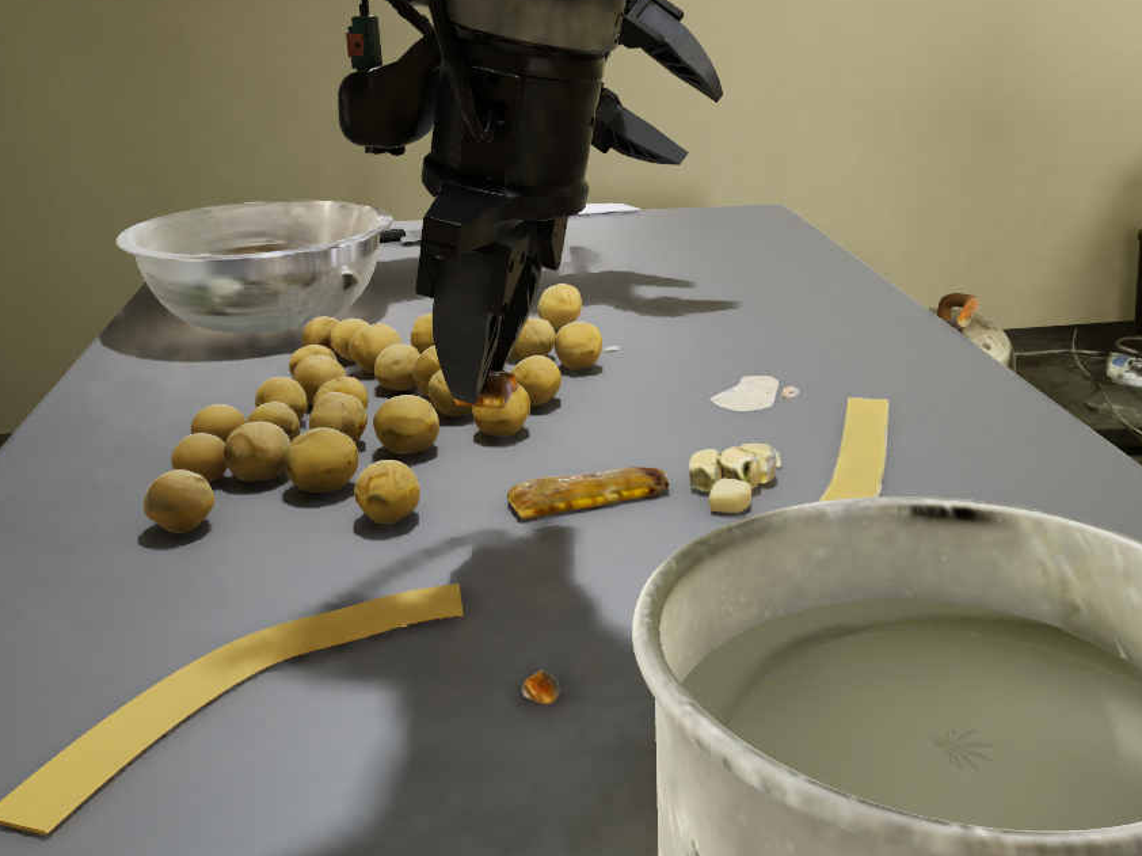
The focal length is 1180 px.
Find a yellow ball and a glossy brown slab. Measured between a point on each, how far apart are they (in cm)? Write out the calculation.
Yellow ball: pixel (193, 494), depth ≈ 58.9 cm
Glossy brown slab: pixel (535, 490), depth ≈ 61.4 cm
Gap across the image ≈ 16.8 cm
Depth gap = 61.4 - 58.9 = 2.5 cm
Total distance = √(gap across the image² + depth gap²) = √(16.8² + 2.5²) = 17.0 cm
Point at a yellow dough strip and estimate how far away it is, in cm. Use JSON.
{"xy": [160, 706], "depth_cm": 45.7}
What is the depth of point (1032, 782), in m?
0.337
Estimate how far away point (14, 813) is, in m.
0.402
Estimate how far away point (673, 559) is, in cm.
37.5
